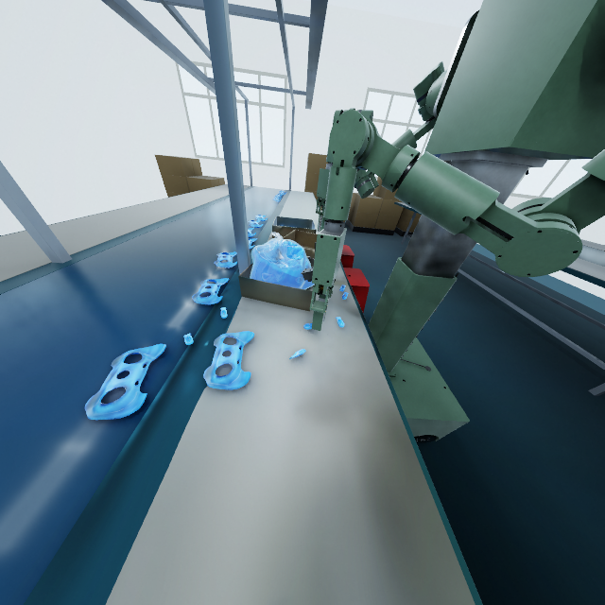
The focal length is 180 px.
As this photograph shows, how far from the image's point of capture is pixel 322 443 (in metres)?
0.298

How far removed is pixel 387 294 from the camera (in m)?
0.718

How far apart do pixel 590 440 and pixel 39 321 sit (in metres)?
2.523

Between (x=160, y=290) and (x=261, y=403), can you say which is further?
(x=160, y=290)

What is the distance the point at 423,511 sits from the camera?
24.7cm

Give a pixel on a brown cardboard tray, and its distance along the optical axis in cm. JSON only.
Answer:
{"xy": [260, 292], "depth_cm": 56.3}

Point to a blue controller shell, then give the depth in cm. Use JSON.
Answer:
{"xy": [92, 409], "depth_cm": 29.3}

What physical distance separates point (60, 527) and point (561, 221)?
2.337 feet

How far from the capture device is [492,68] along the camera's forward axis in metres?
0.359

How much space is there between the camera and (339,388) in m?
0.375

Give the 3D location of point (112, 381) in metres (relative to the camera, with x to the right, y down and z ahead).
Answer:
(-0.346, 0.144, 0.324)

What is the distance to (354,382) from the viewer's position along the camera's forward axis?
1.280 feet

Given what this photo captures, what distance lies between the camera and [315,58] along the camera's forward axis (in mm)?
1265

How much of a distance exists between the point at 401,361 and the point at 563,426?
1.158m

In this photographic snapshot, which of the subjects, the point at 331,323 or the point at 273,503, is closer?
the point at 273,503

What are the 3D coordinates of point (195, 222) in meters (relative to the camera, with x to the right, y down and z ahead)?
(-0.720, -0.536, 1.194)

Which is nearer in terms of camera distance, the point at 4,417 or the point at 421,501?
the point at 421,501

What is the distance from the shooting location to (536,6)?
0.964 ft

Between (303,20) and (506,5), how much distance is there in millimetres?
1360
